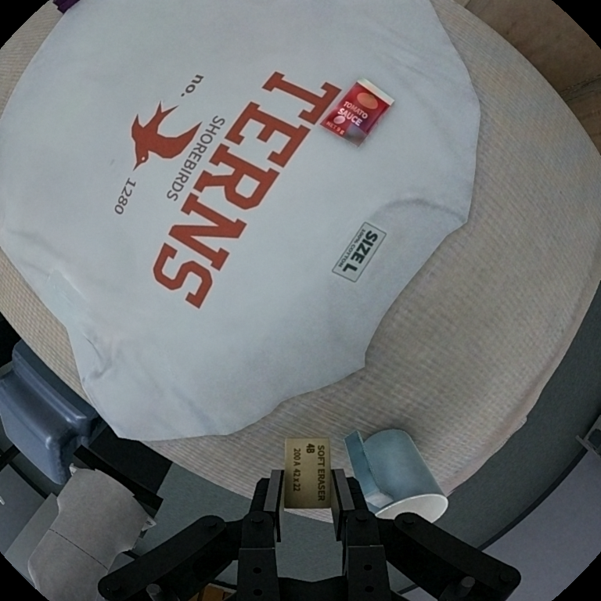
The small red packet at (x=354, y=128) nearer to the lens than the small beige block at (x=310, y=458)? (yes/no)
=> No
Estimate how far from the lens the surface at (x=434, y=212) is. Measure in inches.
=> 8.4
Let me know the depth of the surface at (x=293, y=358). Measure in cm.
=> 24.8
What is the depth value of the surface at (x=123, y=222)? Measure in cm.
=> 21.9
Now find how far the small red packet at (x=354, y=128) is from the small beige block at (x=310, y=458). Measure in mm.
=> 242
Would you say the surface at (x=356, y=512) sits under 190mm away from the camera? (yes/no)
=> Yes
